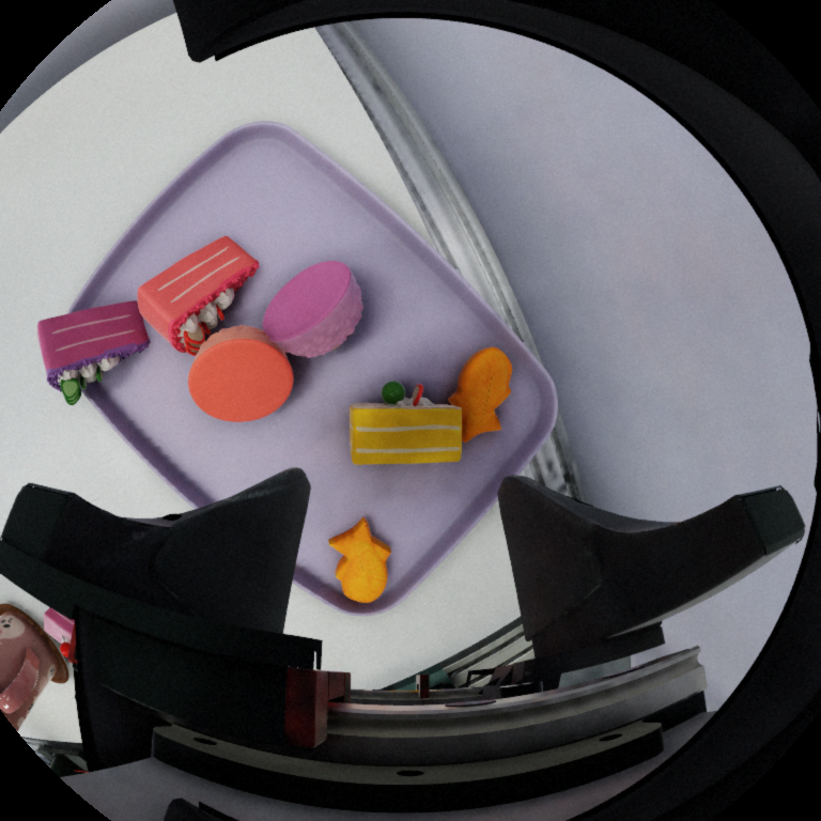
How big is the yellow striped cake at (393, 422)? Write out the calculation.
Real size ≈ 6.5 cm
Opposite edges: (349, 423), (461, 421)
Apparent size = √((461 - 349)² + (423 - 421)²) = 112 px
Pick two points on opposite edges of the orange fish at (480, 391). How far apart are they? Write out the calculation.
Real size ≈ 6.5 cm
Opposite edges: (467, 442), (492, 346)
Apparent size = √((492 - 467)² + (442 - 346)²) = 99 px
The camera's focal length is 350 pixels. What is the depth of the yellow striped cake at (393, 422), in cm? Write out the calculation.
Depth = focal length · real size / apparent size = 350 · 6.5 / 112 = 20.3 cm
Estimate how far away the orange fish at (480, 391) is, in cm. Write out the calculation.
Depth = focal length · real size / apparent size = 350 · 6.5 / 99 = 23.0 cm
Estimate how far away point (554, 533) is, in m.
0.09
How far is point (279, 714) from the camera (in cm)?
2.0
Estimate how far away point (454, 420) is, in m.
0.20
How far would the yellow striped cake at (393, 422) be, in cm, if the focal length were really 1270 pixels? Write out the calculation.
Depth = focal length · real size / apparent size = 1270 · 6.5 / 112 = 73.7 cm
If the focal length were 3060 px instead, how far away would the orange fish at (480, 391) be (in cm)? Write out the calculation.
Depth = focal length · real size / apparent size = 3060 · 6.5 / 99 = 200.9 cm
